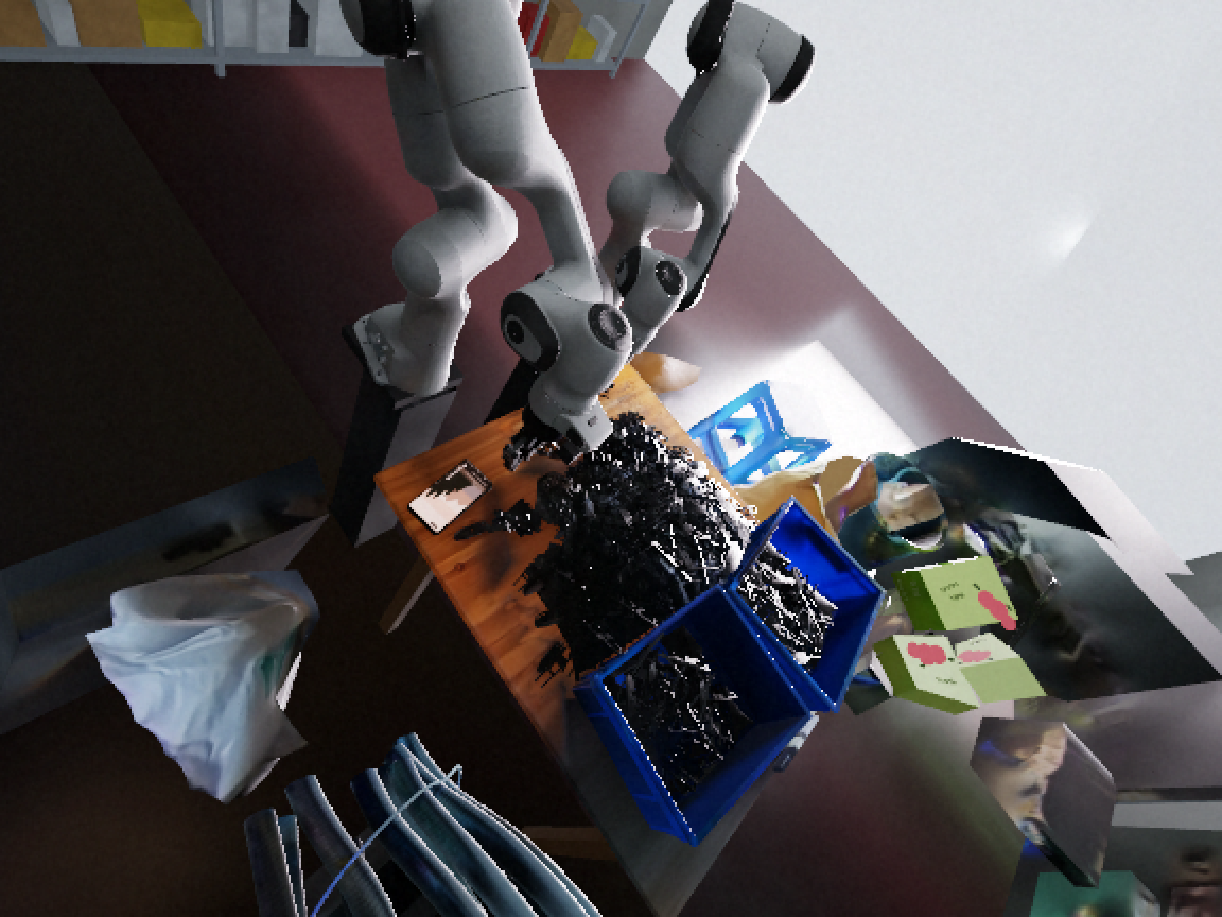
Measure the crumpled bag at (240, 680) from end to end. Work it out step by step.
Physical size ≈ 38.3 cm
Endpoints: (170, 577), (290, 753)
Apparent size = √((290 − 170)² + (753 − 577)²) = 213 px
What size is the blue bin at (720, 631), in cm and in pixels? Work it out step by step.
Physical size ≈ 34.4 cm
Endpoints: (620, 774), (778, 665)
Apparent size = √((778 − 620)² + (774 − 665)²) = 192 px
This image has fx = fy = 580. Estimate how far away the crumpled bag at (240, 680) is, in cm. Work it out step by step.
Depth = focal length × physical size / apparent size = 580 × 38.3 / 213 = 104.3 cm
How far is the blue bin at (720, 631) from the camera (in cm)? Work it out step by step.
Depth = focal length × physical size / apparent size = 580 × 34.4 / 192 = 103.9 cm
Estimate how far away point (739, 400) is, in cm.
230.1
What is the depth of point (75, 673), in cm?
120.0
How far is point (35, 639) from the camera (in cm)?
97.2
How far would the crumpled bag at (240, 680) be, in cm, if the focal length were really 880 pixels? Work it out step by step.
Depth = focal length × physical size / apparent size = 880 × 38.3 / 213 = 158.2 cm
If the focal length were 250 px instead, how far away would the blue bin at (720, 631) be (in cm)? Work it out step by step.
Depth = focal length × physical size / apparent size = 250 × 34.4 / 192 = 44.8 cm
